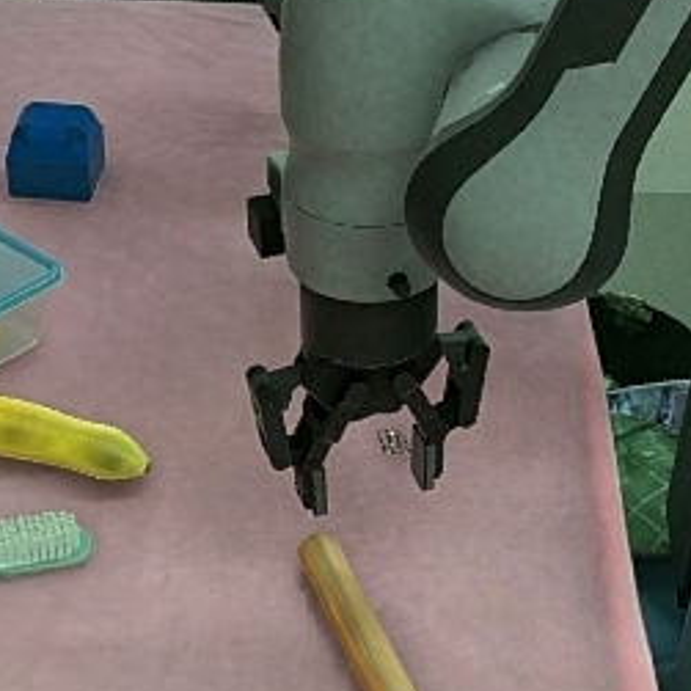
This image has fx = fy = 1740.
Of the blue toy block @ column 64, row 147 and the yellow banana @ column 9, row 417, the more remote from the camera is the blue toy block.
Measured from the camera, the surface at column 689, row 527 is 152.3 cm away.
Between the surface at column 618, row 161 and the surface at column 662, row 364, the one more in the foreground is the surface at column 618, row 161.
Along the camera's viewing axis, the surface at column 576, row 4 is 71.2 cm out.
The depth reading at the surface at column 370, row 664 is 98.7 cm.
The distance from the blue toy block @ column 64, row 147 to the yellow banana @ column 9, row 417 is 33.4 cm.
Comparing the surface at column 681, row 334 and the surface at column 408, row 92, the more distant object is the surface at column 681, row 334.
